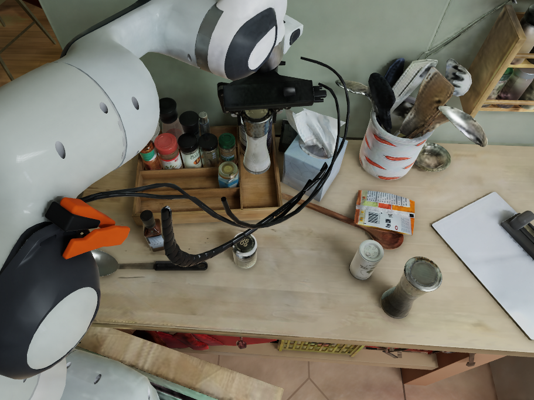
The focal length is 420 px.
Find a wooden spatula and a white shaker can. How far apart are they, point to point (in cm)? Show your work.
Wooden spatula: pixel (433, 88), depth: about 88.3 cm
White shaker can: pixel (371, 252), depth: about 86.9 cm
Gap in the image plane: about 36.5 cm
Depth gap = 88.3 - 86.9 = 1.4 cm
Total distance = sqrt(gap in the image plane^2 + depth gap^2) = sqrt(36.5^2 + 1.4^2) = 36.5 cm
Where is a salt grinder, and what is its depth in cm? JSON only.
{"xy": [255, 148], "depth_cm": 88.9}
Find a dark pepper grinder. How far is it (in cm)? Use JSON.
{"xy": [420, 276], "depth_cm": 75.4}
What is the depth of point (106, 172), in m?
0.375
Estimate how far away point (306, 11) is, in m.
0.849
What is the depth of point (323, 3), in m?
0.832
